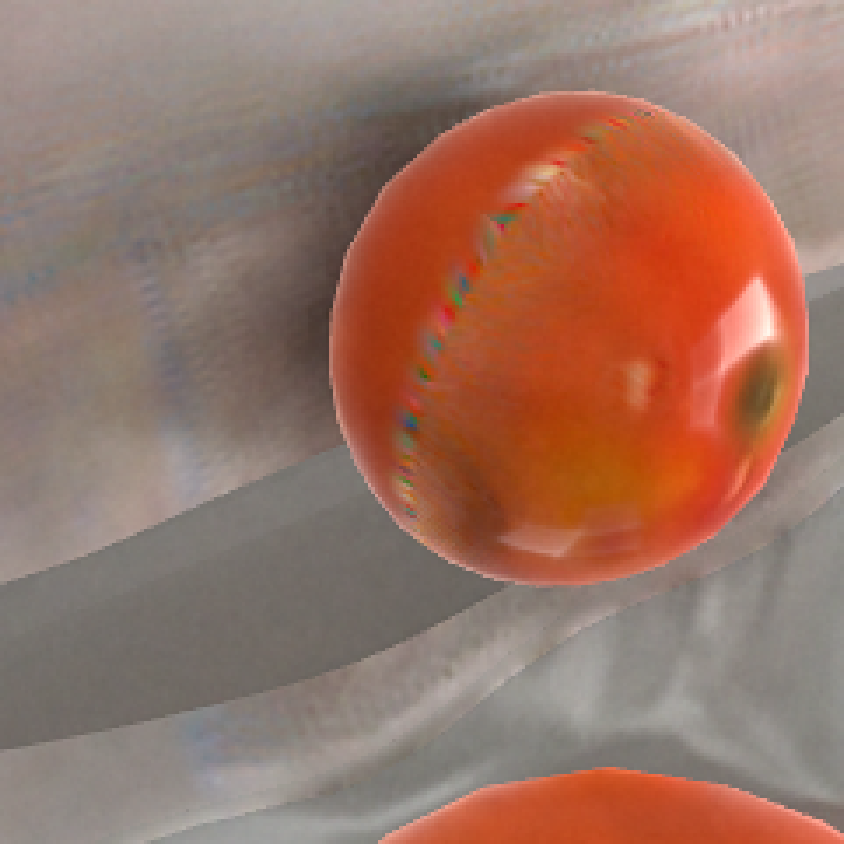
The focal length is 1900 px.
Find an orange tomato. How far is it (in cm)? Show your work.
Position in the image: (499, 365)
Opposite edges: (569, 91), (569, 584)
Size in pixels = 584 - 91 = 493 px
Real size ~ 4.4 cm
Depth = focal length * real size / size in pixels = 1900 * 4.4 / 493 = 17.0 cm
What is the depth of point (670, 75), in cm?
19.8
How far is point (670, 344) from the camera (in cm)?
16.2
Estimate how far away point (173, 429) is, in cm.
19.0
